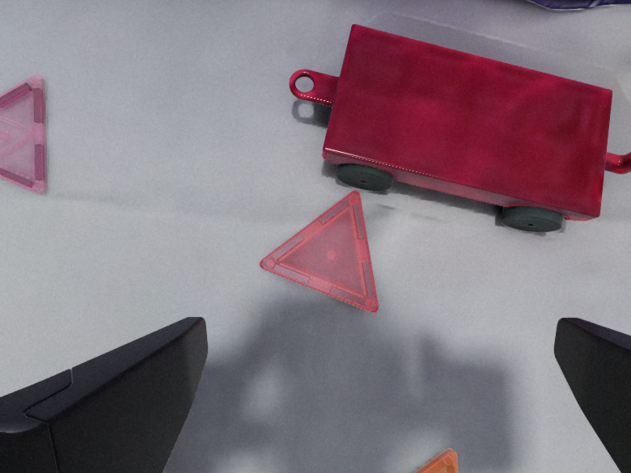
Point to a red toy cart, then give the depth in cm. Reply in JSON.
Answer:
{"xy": [385, 86], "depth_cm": 23.2}

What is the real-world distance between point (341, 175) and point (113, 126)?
0.138 metres

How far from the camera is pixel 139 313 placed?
247 millimetres

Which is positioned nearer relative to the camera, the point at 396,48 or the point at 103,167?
the point at 396,48

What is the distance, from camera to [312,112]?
0.888 ft

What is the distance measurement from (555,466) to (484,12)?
28.5cm

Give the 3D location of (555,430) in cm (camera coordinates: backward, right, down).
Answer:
(-24.6, 13.8, 11.1)

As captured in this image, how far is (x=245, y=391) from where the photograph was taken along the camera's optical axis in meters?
0.242

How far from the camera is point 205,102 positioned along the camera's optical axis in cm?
26.8

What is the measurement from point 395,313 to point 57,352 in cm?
18.6

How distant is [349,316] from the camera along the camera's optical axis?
252 mm

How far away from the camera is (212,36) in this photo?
0.905ft

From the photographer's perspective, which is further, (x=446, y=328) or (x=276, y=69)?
(x=276, y=69)

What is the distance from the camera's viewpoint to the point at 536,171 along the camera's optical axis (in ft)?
0.747

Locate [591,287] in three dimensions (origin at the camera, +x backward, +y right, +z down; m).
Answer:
(-0.261, 0.169, 0.031)

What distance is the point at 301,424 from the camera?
241mm

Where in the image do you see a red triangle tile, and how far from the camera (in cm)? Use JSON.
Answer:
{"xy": [340, 270], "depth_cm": 25.0}

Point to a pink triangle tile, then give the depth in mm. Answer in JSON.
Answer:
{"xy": [12, 129], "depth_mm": 255}
